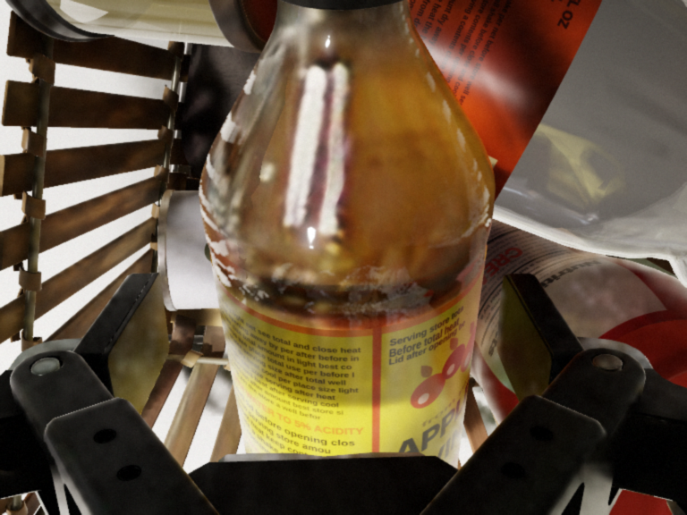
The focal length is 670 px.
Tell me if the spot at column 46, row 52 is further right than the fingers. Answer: no
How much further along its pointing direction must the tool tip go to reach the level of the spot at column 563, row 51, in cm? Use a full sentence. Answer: The approach depth from the fingertips to the spot at column 563, row 51 is about 2.0 centimeters.
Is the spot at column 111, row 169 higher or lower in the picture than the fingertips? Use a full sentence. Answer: The spot at column 111, row 169 is higher in the picture.
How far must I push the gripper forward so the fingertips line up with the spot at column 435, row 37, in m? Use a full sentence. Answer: Along where the gripper points, the separation between its tips and the spot at column 435, row 37 is 0.026 meters.
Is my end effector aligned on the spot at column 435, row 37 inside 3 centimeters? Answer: no
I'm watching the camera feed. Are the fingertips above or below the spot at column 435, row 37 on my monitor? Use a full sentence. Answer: The fingertips appear below the spot at column 435, row 37 in the frame.
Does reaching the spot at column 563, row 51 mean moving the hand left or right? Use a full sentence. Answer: To bring the tool in line with the spot at column 563, row 51, nudge it right.
